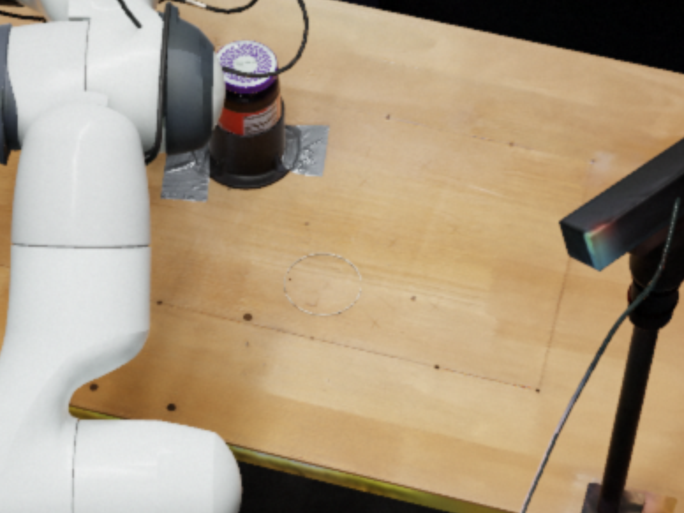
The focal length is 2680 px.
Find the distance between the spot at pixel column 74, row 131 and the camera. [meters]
2.06 meters
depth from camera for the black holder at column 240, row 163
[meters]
2.77 meters
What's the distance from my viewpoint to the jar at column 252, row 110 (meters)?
2.72 meters
